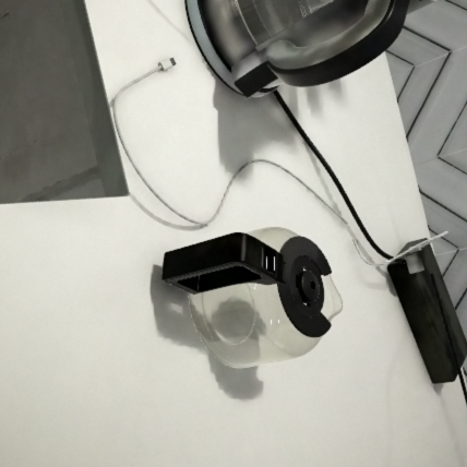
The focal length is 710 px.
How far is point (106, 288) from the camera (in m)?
0.57
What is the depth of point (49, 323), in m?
0.52
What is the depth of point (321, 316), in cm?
64.3
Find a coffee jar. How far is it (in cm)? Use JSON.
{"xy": [275, 314], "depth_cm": 60.4}
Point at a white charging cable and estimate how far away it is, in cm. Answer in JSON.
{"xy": [162, 67], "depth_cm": 67.9}
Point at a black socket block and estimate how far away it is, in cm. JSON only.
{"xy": [417, 259], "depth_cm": 94.1}
